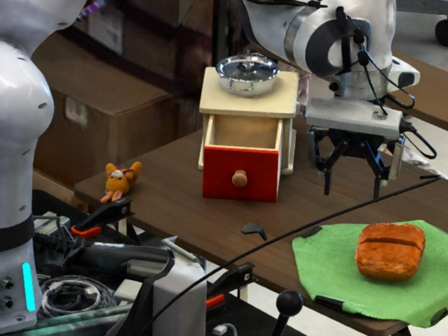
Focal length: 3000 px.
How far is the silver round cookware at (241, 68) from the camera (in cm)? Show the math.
True size ≈ 9.8 cm
Opposite edges: (216, 68), (278, 68)
Size in pixels = 278 − 216 = 62 px
Depth = focal length × true size / size in pixels = 3000 × 9.8 / 62 = 474.2 cm
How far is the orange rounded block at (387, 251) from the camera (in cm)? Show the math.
True size ≈ 9.9 cm
Opposite edges: (355, 250), (422, 253)
Size in pixels = √((422 − 355)² + (253 − 250)²) = 67 px
Depth = focal length × true size / size in pixels = 3000 × 9.9 / 67 = 443.3 cm
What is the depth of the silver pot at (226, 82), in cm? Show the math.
True size ≈ 8.7 cm
Opposite edges: (218, 75), (271, 90)
Size in pixels = √((271 − 218)² + (90 − 75)²) = 55 px
Depth = focal length × true size / size in pixels = 3000 × 8.7 / 55 = 474.5 cm
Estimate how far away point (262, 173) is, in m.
4.59
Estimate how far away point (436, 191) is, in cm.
469.1
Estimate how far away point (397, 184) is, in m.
4.71
